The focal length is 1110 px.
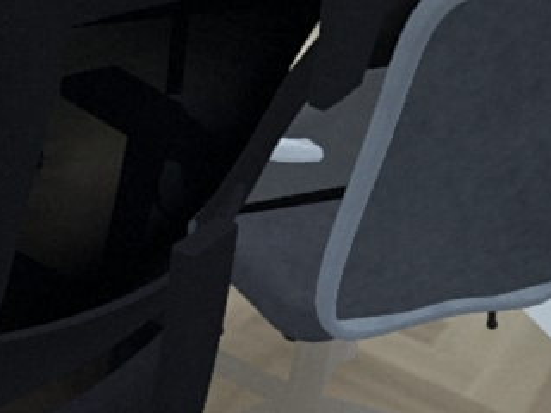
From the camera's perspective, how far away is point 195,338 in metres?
0.905

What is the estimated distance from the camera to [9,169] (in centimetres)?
62.5

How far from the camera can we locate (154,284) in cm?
88.5

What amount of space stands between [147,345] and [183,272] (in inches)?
8.74

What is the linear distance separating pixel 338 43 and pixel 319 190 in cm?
75.3

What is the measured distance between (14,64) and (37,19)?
0.027 m

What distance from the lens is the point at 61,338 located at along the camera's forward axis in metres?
0.834

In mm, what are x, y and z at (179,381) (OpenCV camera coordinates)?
(-78, 144, 913)

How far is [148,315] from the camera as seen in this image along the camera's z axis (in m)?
0.994

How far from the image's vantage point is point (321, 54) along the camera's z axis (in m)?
0.726

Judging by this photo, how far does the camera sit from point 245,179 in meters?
1.063

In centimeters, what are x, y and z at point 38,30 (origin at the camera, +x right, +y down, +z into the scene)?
(-12.1, -9.1, 56.4)

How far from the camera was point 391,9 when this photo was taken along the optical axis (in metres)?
1.083

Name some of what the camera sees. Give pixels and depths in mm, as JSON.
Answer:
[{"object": "office chair", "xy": [62, 92], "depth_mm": 667}]

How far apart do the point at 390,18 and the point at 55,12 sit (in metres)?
0.583
